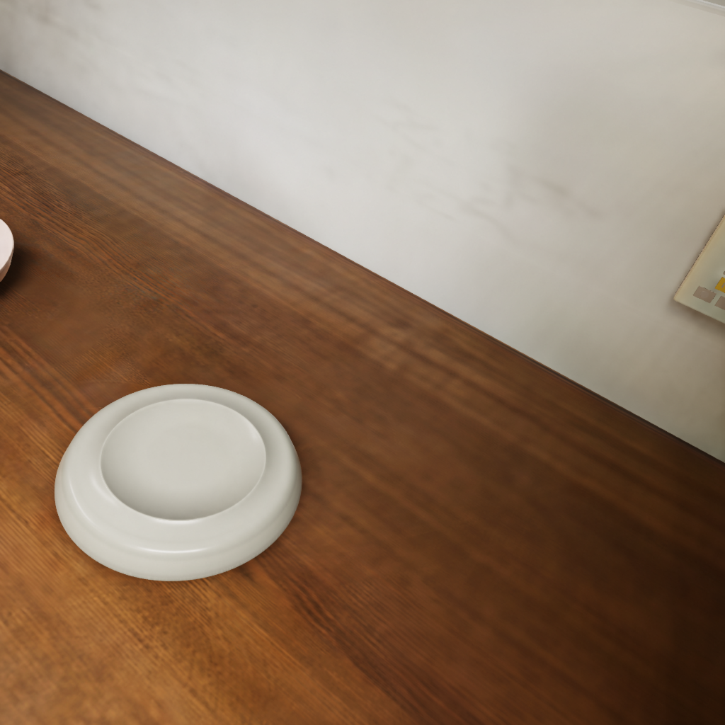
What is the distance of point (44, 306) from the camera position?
0.597 metres

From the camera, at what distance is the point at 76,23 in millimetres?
893

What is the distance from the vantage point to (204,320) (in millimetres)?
631

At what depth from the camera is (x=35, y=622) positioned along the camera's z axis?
370 mm

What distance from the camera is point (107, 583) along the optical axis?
398 mm

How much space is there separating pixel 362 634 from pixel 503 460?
0.222 metres

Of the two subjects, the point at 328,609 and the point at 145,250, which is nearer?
the point at 328,609

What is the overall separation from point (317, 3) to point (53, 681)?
26.25 inches

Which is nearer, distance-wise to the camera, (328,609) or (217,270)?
(328,609)

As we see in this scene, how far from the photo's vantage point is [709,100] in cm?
49.8

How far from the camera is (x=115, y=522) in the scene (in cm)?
40.7

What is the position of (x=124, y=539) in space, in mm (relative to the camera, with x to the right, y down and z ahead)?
(-157, 117, 400)

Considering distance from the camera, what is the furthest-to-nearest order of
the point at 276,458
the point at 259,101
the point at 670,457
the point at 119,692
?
the point at 259,101 > the point at 670,457 > the point at 276,458 > the point at 119,692

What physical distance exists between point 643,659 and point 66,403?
48.9 centimetres

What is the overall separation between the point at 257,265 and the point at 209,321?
131 millimetres

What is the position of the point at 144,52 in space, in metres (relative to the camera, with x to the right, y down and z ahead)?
(-0.303, -0.430, 0.840)

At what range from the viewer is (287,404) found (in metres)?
0.560
